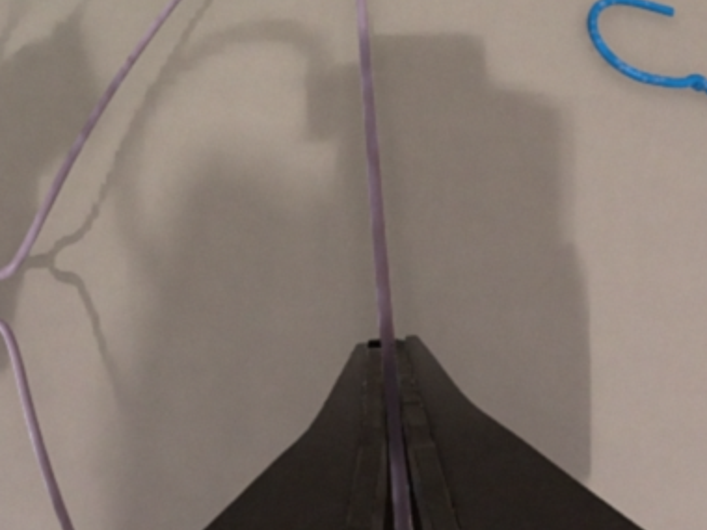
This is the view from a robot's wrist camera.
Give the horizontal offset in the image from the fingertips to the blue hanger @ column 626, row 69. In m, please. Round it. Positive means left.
-0.09

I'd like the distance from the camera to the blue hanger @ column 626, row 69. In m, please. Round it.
0.15

